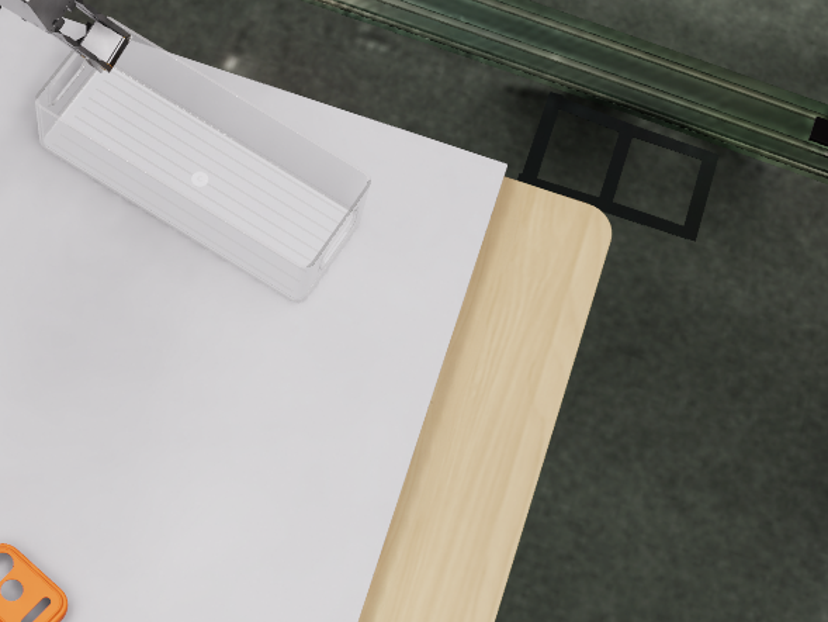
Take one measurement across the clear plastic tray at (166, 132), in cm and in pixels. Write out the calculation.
Actual span ≈ 11.6 cm
Edges: (160, 220), (237, 94)
Span in the image = √((237 - 160)² + (220 - 94)²) = 148 px
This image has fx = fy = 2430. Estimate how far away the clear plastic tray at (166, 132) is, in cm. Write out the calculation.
Depth = focal length · actual span / span in the image = 2430 · 11.6 / 148 = 190.5 cm
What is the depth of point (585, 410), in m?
2.602
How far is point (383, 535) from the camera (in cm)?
183.7
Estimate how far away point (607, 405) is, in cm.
260.6
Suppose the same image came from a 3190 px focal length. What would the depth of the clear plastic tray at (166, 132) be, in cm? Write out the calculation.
Depth = focal length · actual span / span in the image = 3190 · 11.6 / 148 = 250.0 cm
